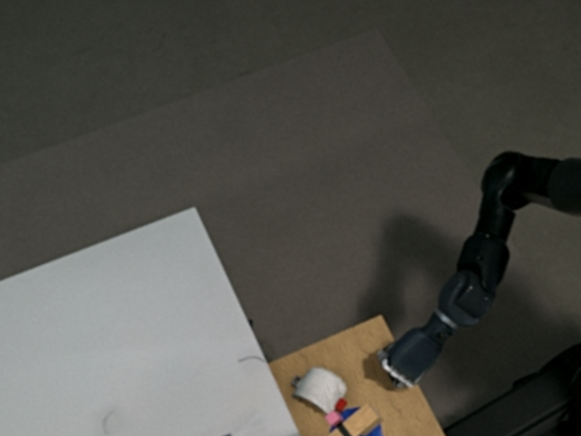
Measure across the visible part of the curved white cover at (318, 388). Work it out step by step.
Actual span: about 11.2 cm
Edge pixels: (295, 376), (347, 403)
Span in the image = sqrt((347 - 295)^2 + (403 - 376)^2) = 59 px
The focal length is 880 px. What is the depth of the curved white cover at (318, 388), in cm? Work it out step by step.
Depth = focal length * actual span / span in the image = 880 * 11.2 / 59 = 167.1 cm
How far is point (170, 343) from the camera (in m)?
1.55
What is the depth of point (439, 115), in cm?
270.6
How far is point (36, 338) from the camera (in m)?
1.54
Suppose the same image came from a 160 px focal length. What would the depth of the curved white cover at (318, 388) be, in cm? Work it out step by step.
Depth = focal length * actual span / span in the image = 160 * 11.2 / 59 = 30.4 cm
